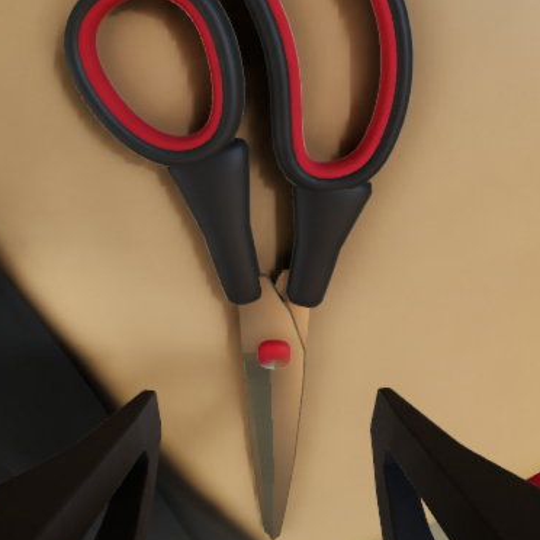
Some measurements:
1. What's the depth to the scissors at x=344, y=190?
11.6 cm
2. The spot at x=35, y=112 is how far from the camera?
11.6 cm
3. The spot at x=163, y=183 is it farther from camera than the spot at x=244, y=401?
No
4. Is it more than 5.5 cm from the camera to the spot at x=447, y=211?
Yes
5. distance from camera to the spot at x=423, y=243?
13.3 cm
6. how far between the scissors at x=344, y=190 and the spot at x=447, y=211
3.5 cm
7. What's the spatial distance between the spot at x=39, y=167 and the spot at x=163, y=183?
3.7 cm
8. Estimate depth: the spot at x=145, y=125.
11.2 cm
